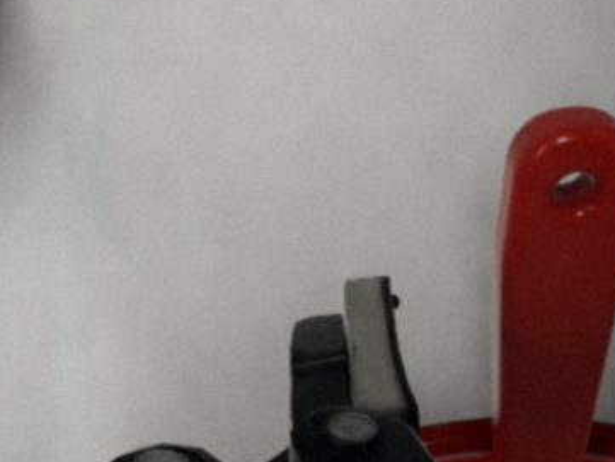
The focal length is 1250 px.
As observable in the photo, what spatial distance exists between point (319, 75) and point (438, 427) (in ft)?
0.262

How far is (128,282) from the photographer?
0.246 metres

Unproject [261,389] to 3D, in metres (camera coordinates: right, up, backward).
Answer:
(-0.009, -0.032, -0.249)

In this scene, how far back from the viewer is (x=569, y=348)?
0.565 ft

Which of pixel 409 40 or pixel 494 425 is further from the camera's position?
pixel 409 40

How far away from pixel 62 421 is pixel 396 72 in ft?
0.316

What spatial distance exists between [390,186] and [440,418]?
4.7 cm

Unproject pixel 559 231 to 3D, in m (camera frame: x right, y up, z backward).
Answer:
(0.032, 0.000, -0.161)

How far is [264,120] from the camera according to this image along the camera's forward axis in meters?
0.244

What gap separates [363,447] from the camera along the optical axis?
11.8cm

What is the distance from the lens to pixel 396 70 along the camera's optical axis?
9.58 inches

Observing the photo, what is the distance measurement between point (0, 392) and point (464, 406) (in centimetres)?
9.3

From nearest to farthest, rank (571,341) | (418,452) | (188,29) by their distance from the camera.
(418,452)
(571,341)
(188,29)

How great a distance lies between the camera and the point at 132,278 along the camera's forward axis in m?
0.246

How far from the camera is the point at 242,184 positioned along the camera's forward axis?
245mm

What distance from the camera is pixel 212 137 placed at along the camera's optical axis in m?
0.244

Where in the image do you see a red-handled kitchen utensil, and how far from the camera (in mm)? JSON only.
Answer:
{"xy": [551, 319], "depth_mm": 169}

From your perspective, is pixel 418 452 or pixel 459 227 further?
pixel 459 227
